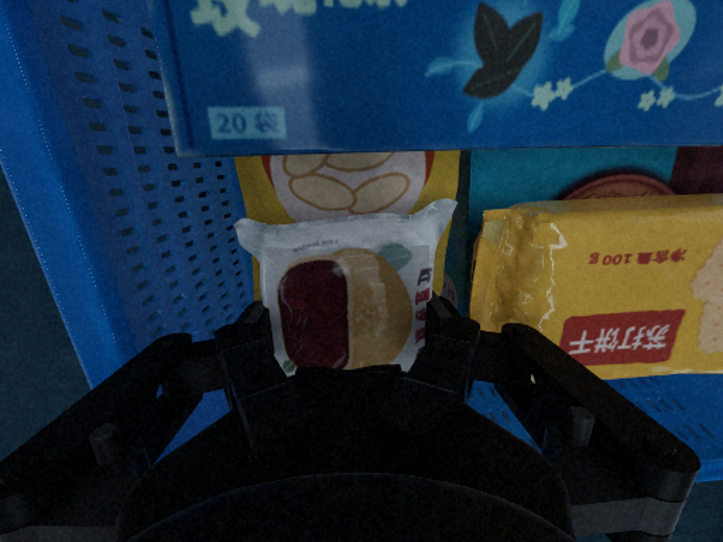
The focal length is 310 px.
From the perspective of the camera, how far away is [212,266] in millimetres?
173

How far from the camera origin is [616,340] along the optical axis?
13.3cm

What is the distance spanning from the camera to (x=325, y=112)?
8.0 cm

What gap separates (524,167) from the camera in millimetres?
147

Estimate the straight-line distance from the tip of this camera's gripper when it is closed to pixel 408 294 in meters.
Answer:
0.040

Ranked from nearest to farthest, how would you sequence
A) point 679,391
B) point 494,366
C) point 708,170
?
point 494,366 → point 708,170 → point 679,391

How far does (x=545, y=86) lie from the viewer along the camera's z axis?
0.285ft

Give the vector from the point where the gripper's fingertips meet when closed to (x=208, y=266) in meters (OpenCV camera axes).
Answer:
(-0.078, -0.021, 0.012)

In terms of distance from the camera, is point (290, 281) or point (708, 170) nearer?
point (290, 281)

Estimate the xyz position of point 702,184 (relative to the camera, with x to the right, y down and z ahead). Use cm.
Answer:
(17.1, -4.4, 15.5)

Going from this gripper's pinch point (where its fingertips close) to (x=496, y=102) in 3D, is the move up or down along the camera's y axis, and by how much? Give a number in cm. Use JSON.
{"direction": "up", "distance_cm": 6.5}

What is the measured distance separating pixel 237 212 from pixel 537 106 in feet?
0.544

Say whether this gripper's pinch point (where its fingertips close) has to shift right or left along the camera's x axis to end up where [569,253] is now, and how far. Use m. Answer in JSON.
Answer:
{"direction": "right", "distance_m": 0.086}

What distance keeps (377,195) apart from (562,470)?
111 mm

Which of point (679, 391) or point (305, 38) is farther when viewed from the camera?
point (679, 391)

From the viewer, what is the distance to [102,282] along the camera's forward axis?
10.9cm

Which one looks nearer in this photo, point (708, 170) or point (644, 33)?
point (644, 33)

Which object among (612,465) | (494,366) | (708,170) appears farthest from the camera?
(708,170)

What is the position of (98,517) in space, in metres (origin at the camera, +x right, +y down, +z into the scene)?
(-0.049, 0.046, 0.058)

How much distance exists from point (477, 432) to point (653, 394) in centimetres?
20.1

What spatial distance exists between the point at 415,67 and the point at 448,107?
0.014m

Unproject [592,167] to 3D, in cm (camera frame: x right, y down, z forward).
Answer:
(11.2, -5.0, 15.0)

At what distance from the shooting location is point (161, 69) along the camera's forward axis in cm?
7.2

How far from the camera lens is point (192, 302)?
0.158 metres

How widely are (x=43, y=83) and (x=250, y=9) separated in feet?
0.229

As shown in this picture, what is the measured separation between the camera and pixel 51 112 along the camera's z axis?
0.302 ft
